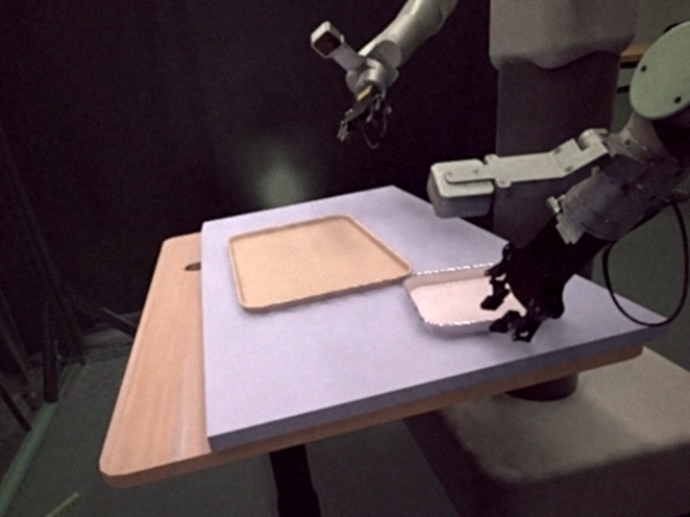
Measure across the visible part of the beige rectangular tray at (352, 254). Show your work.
True size ≈ 26.5 cm
Edge pixels: (234, 277), (388, 246)
Size in the image = √((388 − 234)² + (277 − 246)²) = 157 px
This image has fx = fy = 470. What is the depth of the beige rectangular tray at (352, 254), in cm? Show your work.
Depth = focal length × true size / size in the image = 470 × 26.5 / 157 = 79.3 cm
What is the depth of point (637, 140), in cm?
33.9
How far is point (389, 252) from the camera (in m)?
0.768
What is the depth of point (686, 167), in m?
0.332
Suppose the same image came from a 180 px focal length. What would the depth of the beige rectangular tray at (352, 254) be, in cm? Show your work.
Depth = focal length × true size / size in the image = 180 × 26.5 / 157 = 30.4 cm
